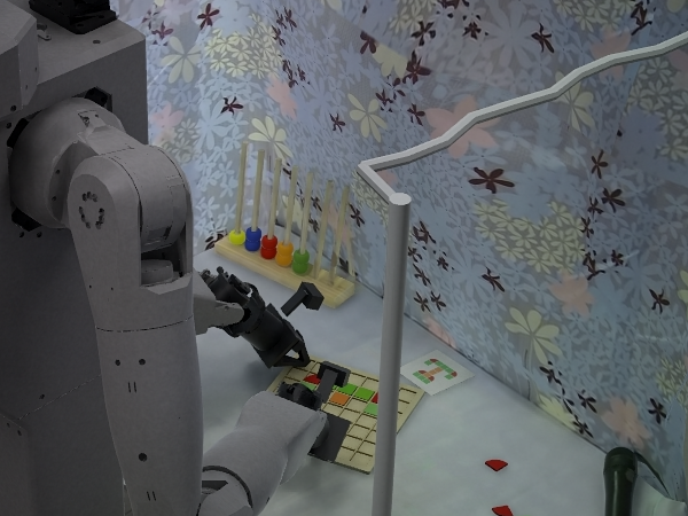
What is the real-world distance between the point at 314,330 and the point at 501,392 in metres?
0.33

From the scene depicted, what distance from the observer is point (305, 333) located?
3285 mm

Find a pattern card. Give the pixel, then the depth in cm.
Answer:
(439, 365), 322.3 cm

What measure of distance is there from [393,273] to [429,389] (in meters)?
1.20

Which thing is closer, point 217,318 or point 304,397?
point 304,397

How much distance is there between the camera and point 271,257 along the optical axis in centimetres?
340.8

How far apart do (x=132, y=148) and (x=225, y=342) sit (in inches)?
39.34

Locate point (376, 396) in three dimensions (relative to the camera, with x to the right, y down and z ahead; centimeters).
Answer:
(5.1, 21.7, 314.3)

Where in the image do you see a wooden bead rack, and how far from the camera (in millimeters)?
(271, 268), 3393 millimeters

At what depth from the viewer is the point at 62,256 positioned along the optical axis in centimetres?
244.2

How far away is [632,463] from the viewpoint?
2974 mm

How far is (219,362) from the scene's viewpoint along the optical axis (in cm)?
321.3

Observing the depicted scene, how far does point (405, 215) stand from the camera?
195.4cm

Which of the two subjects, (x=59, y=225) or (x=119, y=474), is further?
(x=119, y=474)

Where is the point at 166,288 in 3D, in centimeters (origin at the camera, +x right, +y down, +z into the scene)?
(-20.1, 3.4, 227.3)

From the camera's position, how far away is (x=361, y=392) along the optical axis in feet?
10.33

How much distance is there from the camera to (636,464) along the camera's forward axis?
298.7 centimetres

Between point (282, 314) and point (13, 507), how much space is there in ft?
2.58

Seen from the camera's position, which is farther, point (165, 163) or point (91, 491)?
point (91, 491)
